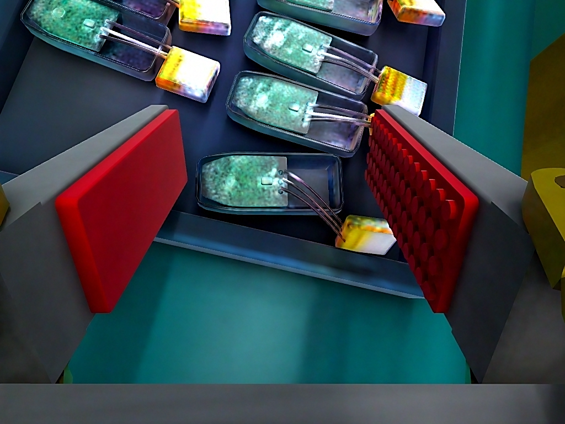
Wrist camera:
The 3D distance between the point at <181, 248> and the board located at <238, 179> comes to 0.034 metres.
Judging by eye, the board located at <238, 179> is 0.112 metres from the camera.
The scene depth at the point at <286, 420> is 0.022 metres.
